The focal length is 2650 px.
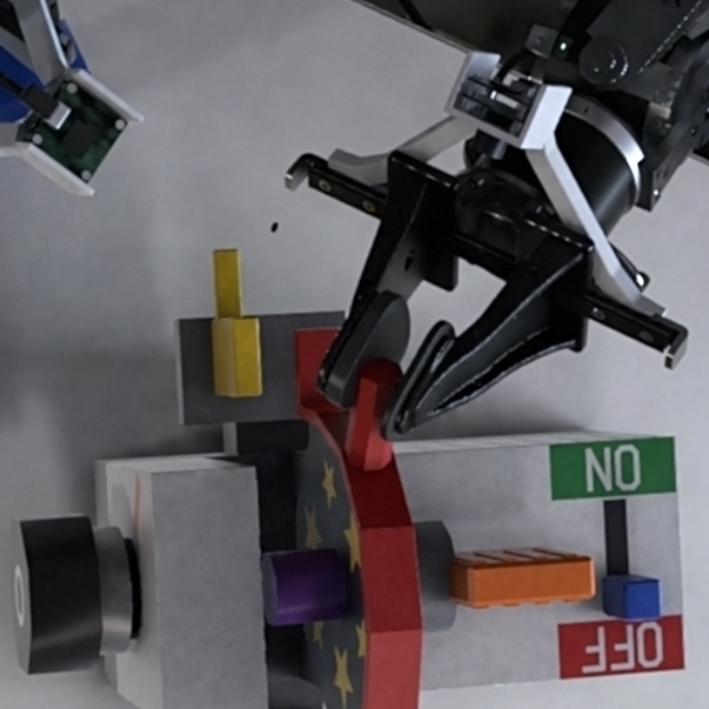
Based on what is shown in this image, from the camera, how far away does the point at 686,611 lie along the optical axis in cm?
119.9

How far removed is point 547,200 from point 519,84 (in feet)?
0.18

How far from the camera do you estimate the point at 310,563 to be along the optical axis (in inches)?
39.84

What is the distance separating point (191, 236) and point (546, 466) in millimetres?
188

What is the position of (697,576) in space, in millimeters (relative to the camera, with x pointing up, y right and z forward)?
(-100, 155, 1200)

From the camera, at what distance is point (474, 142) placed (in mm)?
940

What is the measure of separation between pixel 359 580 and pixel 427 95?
26.7 centimetres

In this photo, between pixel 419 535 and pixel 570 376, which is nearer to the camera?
pixel 419 535

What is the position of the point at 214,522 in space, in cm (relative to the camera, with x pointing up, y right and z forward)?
(-6.4, -5.3, 100.8)

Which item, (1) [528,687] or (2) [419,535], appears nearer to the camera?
(2) [419,535]

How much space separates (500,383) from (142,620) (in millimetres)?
224

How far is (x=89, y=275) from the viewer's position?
113.0 centimetres

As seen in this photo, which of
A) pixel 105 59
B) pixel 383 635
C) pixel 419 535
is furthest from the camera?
pixel 105 59

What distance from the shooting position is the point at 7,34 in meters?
0.96

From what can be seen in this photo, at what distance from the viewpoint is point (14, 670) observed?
1121 mm

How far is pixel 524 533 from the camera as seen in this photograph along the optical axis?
107.4cm

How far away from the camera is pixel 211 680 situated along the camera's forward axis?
1007 millimetres
